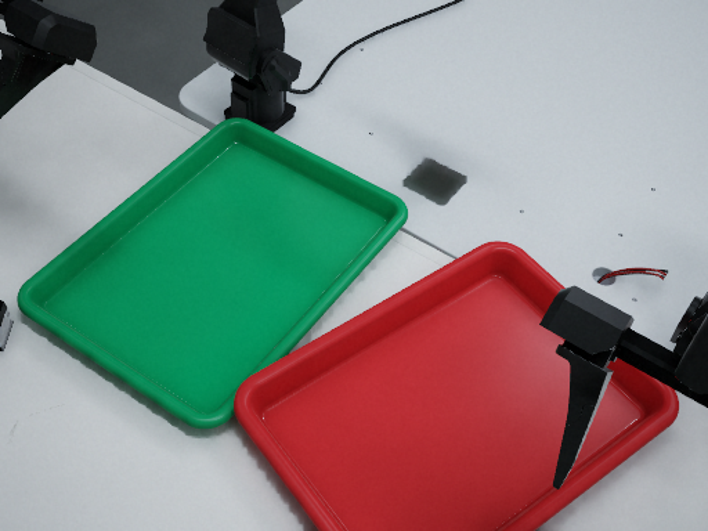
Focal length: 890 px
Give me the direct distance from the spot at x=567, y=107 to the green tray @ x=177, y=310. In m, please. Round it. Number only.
0.57
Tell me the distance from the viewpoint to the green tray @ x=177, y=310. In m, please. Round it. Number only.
0.88
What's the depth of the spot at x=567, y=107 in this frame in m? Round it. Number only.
1.14
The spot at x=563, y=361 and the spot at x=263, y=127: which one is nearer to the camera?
spot at x=563, y=361
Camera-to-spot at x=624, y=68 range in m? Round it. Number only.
1.20
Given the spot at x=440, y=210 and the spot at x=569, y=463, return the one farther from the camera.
spot at x=440, y=210
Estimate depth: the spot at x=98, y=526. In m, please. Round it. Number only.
0.74
